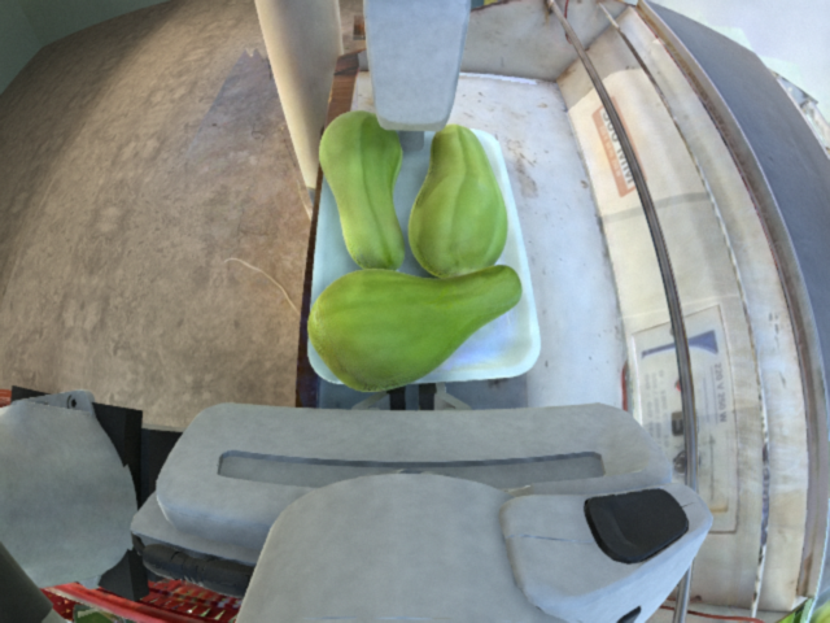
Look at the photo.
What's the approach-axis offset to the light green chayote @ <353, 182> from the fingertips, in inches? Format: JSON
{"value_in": 1.5}

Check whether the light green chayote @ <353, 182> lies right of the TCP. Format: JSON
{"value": false}

